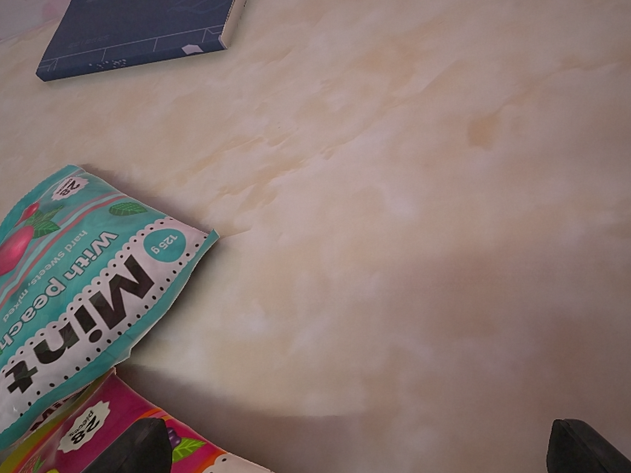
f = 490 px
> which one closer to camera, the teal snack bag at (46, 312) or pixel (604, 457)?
Pixel (604, 457).
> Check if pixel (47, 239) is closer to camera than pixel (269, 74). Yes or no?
Yes.
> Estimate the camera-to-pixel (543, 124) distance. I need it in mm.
218mm.
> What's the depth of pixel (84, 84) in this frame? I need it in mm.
386mm.
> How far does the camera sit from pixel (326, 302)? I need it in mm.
218mm.
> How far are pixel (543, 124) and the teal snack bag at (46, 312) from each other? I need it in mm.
242mm.
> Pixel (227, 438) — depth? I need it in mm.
206mm.
